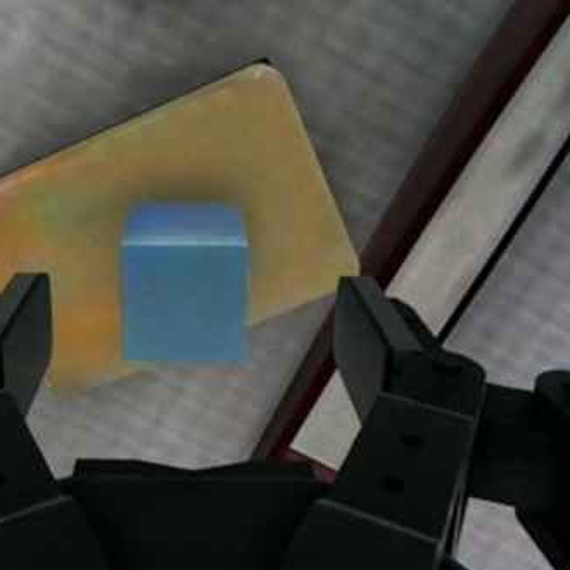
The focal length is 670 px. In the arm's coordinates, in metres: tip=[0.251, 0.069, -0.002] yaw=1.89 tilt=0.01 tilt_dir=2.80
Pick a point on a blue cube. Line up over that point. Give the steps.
Blue cube: at (206, 299)
Going straight down, the gripper lands at: (193, 290)
Error right in the picture ≈ 0.003 m
Error up in the picture ≈ -0.002 m
Picture right, in the arm's axes = (cos(yaw), sin(yaw)) = (cos(1.89), sin(1.89)) = (-0.314, 0.949)
Picture up, in the arm's axes = (-sin(yaw), cos(yaw)) = (-0.949, -0.314)
Move = error right · picture right + error up · picture up = 0.003 · (-0.314, 0.949) + (-0.002) · (-0.949, -0.314) = (0.001, 0.003) m
Goal = tip + move = (0.251, 0.069) + (0.001, 0.003) = (0.252, 0.072) m
Length of the move = √(0.001² + 0.003²) = 0.003 m
Lined up before the move (within 0.02 m)? 0.003 < 0.02, so yes
